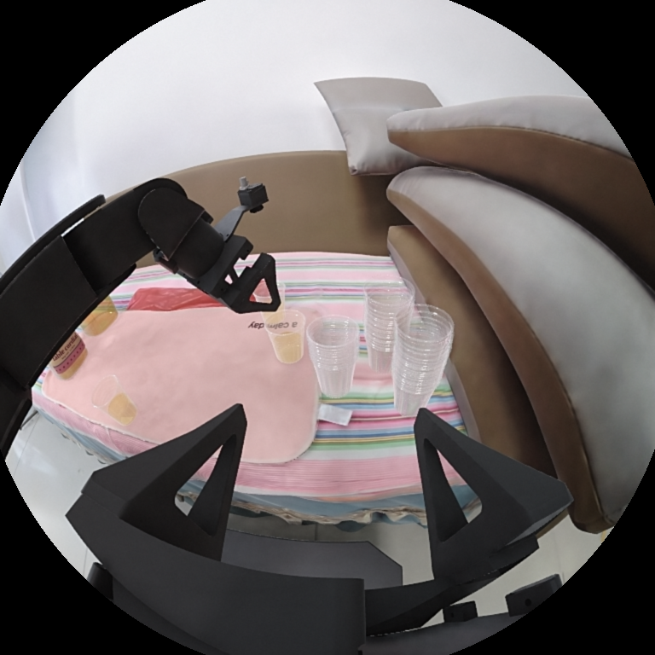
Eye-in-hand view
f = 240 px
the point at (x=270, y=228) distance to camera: 30.2 inches.
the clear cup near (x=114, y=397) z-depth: 10.0 inches.
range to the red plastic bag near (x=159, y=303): 21.9 inches.
